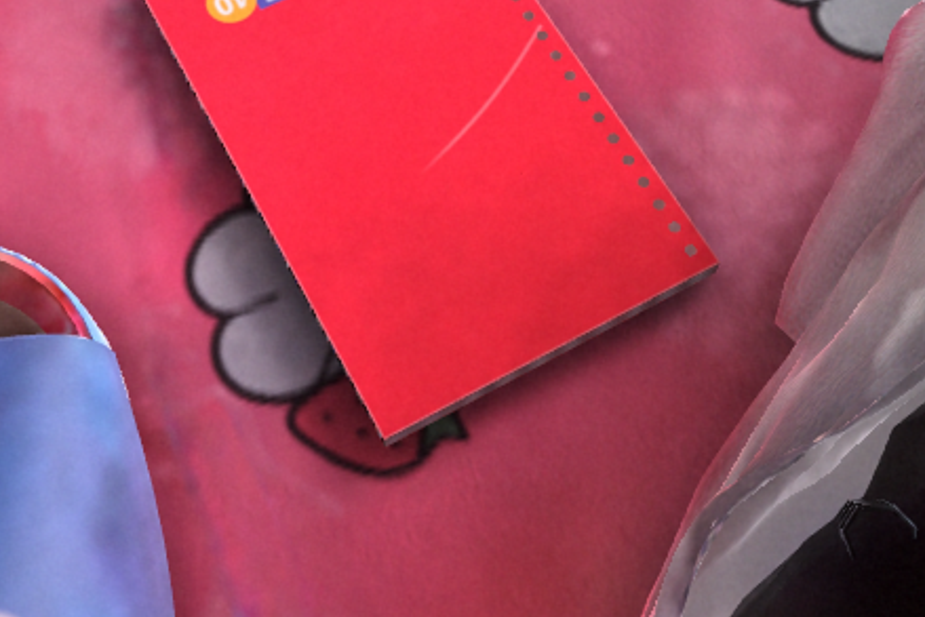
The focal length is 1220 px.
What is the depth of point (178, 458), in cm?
24.8
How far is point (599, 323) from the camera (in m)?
0.252
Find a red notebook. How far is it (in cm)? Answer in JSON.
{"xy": [439, 251], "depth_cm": 25.9}
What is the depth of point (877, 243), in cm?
22.7
